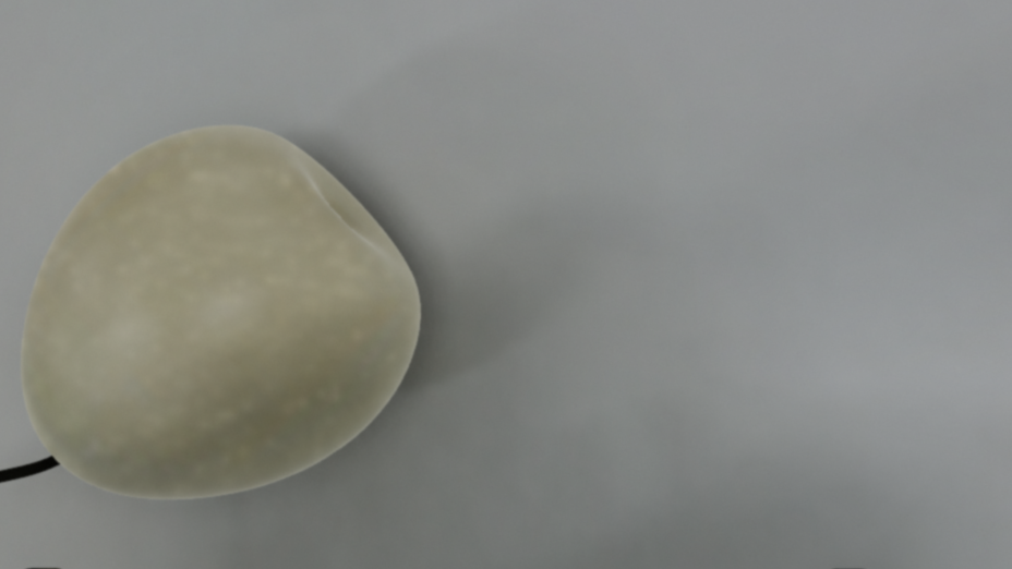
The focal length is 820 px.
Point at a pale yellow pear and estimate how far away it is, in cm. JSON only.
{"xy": [190, 299], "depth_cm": 13.8}
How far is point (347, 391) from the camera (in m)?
0.153
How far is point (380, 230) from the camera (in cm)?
18.6
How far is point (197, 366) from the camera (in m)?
0.139
